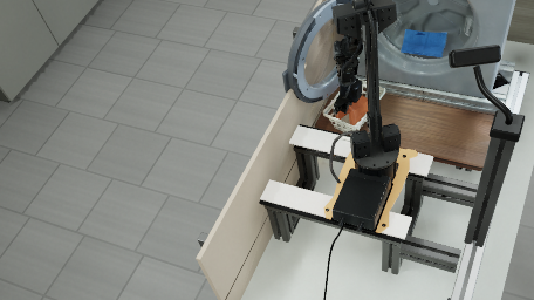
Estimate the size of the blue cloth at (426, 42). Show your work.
Physical size ≈ 10.6 cm
Endpoints: (402, 40), (446, 45)
Size in pixels = √((446 - 402)² + (45 - 40)²) = 44 px
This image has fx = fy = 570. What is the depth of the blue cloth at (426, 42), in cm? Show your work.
Distance = focal length × physical size / size in pixels = 570 × 10.6 / 44 = 137.3 cm
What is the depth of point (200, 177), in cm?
255.5
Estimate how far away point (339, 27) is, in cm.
98.2
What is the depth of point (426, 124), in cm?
143.1
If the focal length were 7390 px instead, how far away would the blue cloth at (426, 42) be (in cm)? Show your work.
Distance = focal length × physical size / size in pixels = 7390 × 10.6 / 44 = 1780.3 cm
